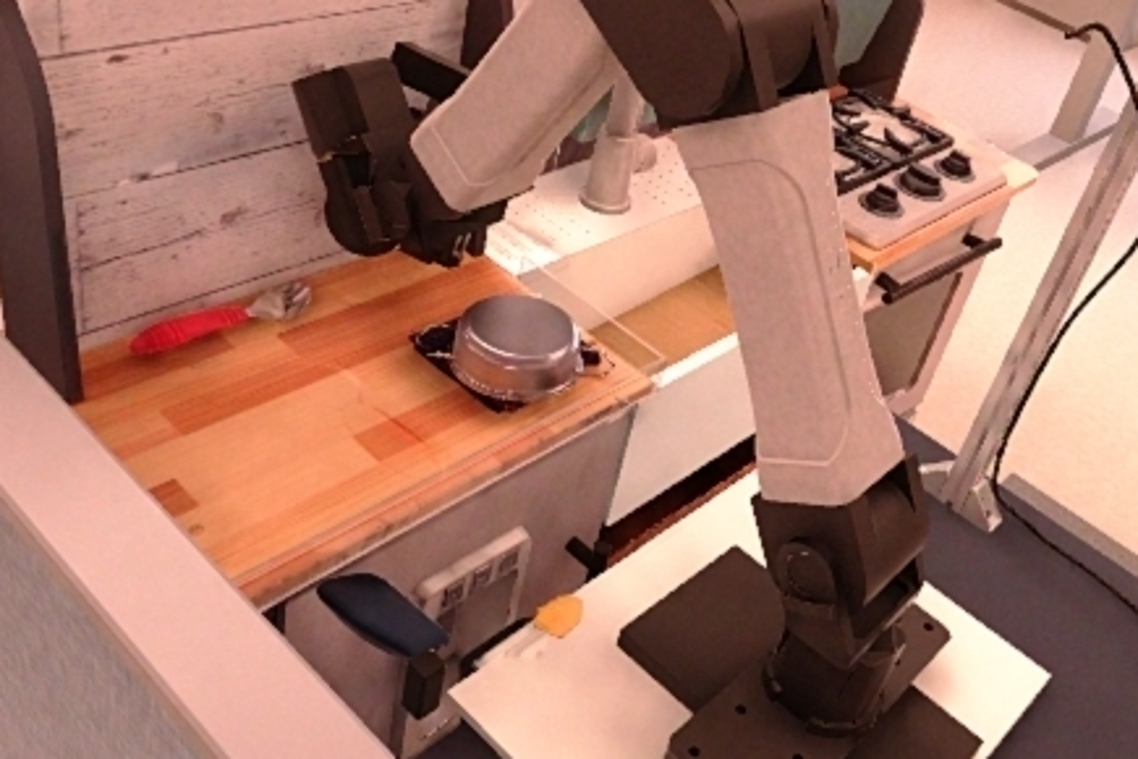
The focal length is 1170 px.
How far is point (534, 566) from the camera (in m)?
0.93
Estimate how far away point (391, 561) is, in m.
0.76
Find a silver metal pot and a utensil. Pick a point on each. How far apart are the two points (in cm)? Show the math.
Silver metal pot: at (503, 349), depth ~ 81.5 cm
Utensil: at (207, 320), depth ~ 81.9 cm
Gap in the image plane ~ 20.8 cm
Depth gap = 81.9 - 81.5 = 0.4 cm
Straight-line distance = sqrt(gap in the image plane**2 + depth gap**2) = sqrt(20.8**2 + 0.4**2) = 20.8 cm
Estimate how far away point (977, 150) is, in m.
1.41
